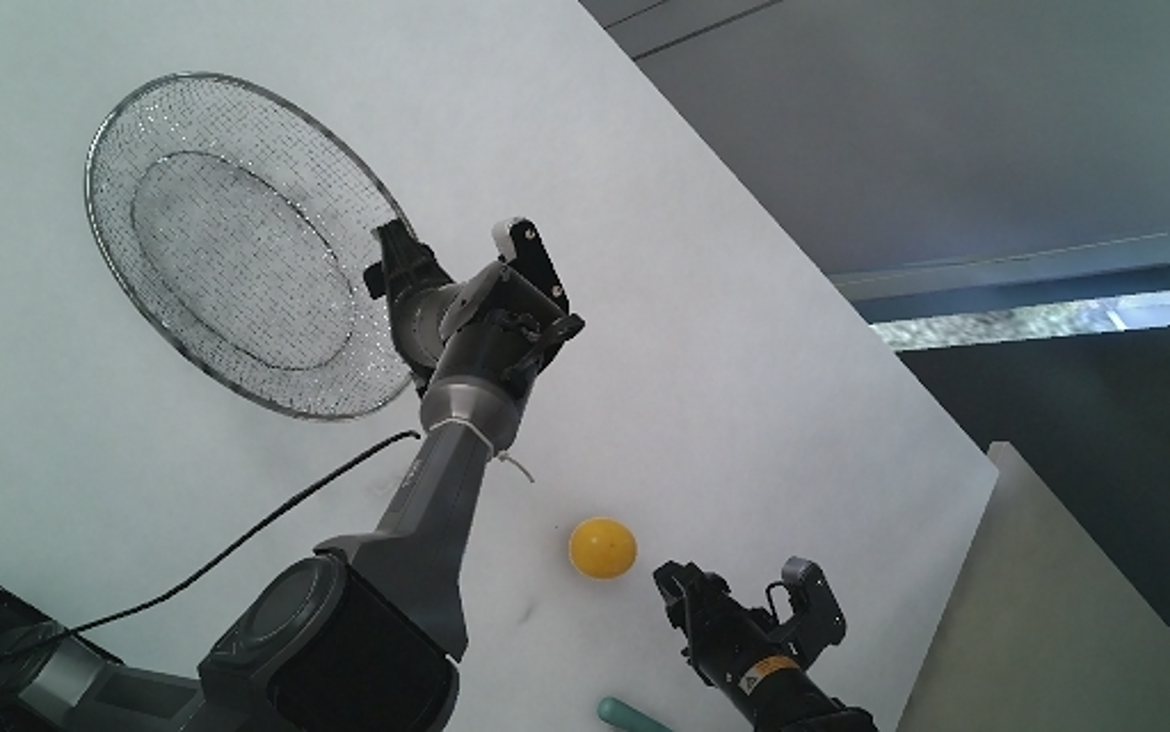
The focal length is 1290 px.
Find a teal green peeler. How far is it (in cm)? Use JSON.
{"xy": [608, 710], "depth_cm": 121.6}
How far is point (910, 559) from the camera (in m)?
1.51
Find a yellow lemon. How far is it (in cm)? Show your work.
Pixel: (613, 552)
Edge pixels: (579, 526), (625, 572)
Span in pixels = √((625 - 579)² + (572 - 526)²) = 65 px
Physical span ≈ 6.1 cm
Distance from the camera = focal length · physical span / span in pixels = 1290 · 6.1 / 65 = 121.1 cm
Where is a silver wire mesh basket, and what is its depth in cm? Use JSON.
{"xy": [87, 177], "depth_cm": 91.3}
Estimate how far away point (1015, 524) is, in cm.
165.3
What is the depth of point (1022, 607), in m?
1.65
